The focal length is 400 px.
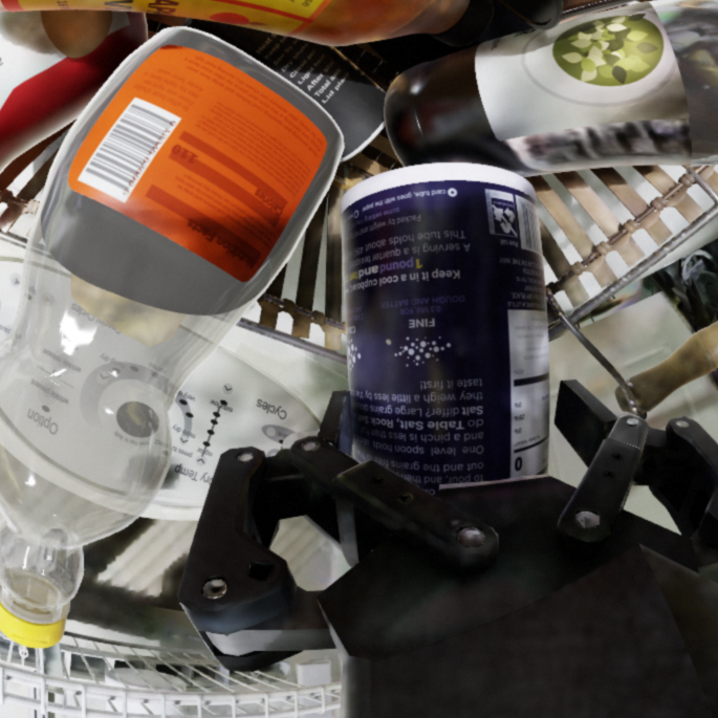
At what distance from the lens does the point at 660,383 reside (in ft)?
0.520

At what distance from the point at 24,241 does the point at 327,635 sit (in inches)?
7.04

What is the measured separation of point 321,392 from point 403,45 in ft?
0.966

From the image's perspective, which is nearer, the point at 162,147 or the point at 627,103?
the point at 627,103

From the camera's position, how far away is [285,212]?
0.423 feet

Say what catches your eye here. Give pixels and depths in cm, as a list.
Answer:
- slatted basket (713, 350): 13.6 cm
- clear bottle (220, 150): 10.9 cm

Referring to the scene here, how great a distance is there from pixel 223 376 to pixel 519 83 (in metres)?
0.283

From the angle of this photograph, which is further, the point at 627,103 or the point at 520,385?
the point at 520,385

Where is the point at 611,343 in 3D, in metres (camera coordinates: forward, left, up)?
(1.338, -0.973, 0.057)

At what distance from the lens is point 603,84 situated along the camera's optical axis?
0.081 m

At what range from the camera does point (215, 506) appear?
0.088m

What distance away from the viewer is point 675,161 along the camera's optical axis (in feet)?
0.300

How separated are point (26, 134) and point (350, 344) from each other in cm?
15.4

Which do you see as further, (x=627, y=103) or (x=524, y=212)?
(x=524, y=212)

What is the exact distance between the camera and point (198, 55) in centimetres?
10.0

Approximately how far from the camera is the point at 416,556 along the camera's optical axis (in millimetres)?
75

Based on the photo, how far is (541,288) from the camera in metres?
0.136

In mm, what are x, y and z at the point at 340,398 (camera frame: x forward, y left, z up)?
(147, 7, -15)
